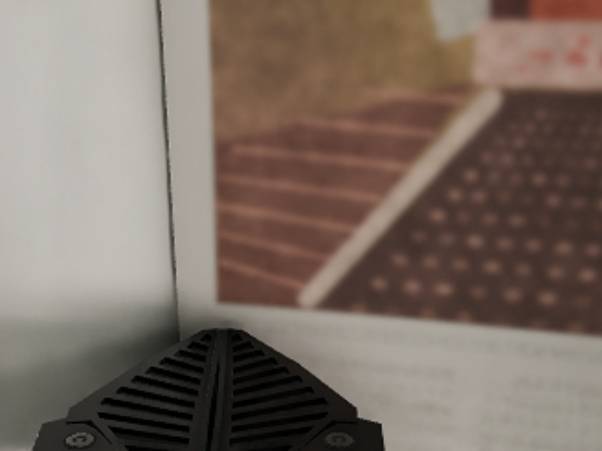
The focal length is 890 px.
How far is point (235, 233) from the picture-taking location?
187 millimetres

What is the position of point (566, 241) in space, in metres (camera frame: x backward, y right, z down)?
(-0.173, 0.051, 0.003)

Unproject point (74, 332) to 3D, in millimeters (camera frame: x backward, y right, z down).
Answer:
(-187, -48, 23)

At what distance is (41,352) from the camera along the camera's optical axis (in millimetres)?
184

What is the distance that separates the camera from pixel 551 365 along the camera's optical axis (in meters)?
0.180

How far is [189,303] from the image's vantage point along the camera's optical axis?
7.64 inches

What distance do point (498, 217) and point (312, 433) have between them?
5.7 centimetres

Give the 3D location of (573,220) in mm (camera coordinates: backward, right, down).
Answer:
(-172, 52, -1)

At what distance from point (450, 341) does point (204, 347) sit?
0.051 metres

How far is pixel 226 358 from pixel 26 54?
0.071 meters

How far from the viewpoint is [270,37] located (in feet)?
0.573

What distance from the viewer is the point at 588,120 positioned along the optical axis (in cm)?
16.6

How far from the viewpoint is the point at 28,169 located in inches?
6.87

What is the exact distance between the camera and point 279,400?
16.2 cm

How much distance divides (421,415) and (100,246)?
7.7cm

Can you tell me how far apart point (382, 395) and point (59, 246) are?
0.075m

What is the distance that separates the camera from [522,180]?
172 mm
